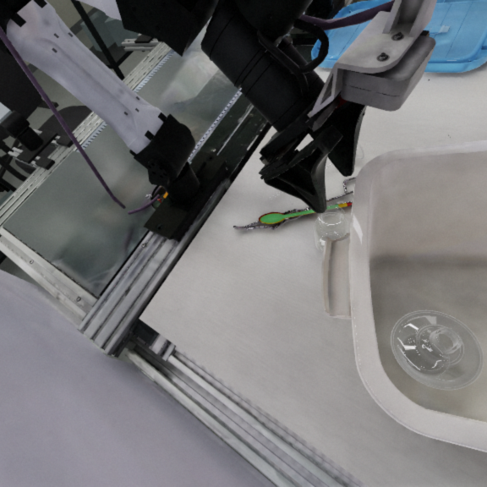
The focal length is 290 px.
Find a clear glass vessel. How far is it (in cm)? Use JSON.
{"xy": [435, 357], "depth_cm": 27.0}
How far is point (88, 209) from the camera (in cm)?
66.0
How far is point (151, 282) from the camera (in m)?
0.505
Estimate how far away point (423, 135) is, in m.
0.482
